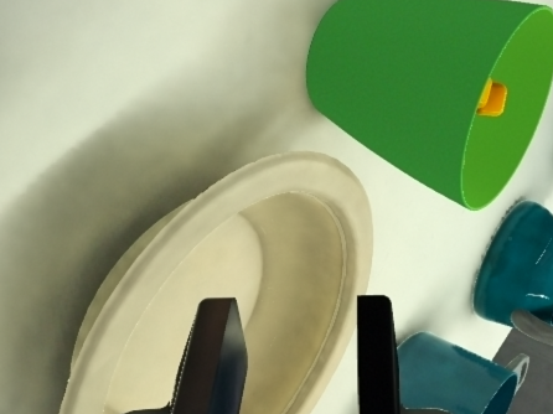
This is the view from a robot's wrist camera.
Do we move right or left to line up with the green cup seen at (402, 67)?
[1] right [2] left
1
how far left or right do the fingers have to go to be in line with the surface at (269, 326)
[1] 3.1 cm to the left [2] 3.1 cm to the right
1
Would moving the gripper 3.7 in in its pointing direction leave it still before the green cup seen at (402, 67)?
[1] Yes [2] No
1
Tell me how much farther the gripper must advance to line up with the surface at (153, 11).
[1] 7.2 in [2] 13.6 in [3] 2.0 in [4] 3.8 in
4
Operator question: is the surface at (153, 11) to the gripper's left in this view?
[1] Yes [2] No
1
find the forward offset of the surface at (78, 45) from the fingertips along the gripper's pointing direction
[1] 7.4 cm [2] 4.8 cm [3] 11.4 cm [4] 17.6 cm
1
